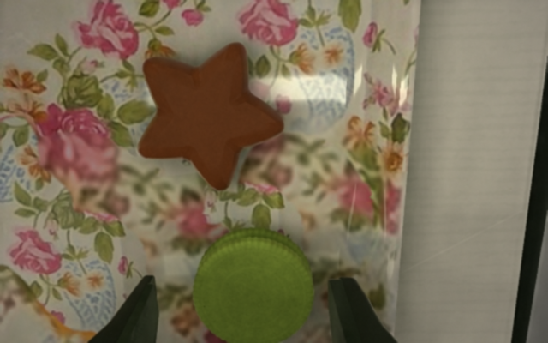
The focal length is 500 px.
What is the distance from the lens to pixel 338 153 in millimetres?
177

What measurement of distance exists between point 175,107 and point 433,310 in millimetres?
130

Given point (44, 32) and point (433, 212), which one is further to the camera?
point (433, 212)

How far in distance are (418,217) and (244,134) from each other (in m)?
0.076

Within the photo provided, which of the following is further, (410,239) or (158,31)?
(410,239)

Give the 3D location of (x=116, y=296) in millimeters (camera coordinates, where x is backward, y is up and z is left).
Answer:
(-194, -49, 62)

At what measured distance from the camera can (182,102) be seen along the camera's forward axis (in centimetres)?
15.9

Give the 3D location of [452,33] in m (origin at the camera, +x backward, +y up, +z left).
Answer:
(-0.169, 0.047, -0.061)

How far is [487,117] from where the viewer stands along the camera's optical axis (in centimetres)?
17.7

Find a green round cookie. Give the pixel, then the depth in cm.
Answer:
[253,294], 17.9 cm

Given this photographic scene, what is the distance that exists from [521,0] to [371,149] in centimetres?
7.0

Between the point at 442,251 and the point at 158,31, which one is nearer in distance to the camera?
the point at 158,31

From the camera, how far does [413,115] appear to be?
177mm

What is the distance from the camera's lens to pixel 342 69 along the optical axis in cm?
16.8

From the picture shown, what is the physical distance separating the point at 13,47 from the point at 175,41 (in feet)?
0.180

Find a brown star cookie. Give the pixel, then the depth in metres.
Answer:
(199,111), 0.160 metres

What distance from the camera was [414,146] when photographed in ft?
0.592

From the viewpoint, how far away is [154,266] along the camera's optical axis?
19.0 centimetres

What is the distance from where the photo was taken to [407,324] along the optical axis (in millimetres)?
203
